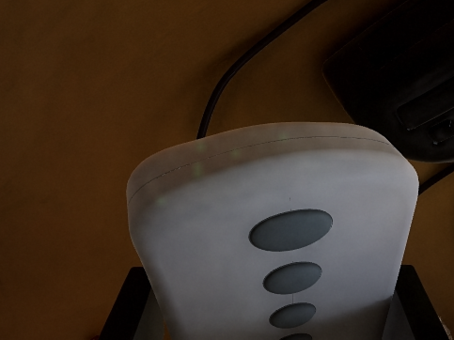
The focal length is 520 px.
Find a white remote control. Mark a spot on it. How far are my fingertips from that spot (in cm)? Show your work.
Where the fingertips would meet: at (271, 290), depth ≈ 13.9 cm
White remote control: at (331, 234), depth ≈ 10.4 cm
Ahead = object depth - fingertip depth = 10.4 - 13.9 = -3.5 cm
Right of the fingertips ≈ 1.2 cm
Down from the fingertips ≈ -2.2 cm
Total distance = √(ahead² + right² + down²) = √((-3.5)² + 1.2² + (-2.2)²) = 4.3 cm
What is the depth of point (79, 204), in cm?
26.0
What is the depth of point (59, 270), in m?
0.283
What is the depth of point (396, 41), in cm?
20.3
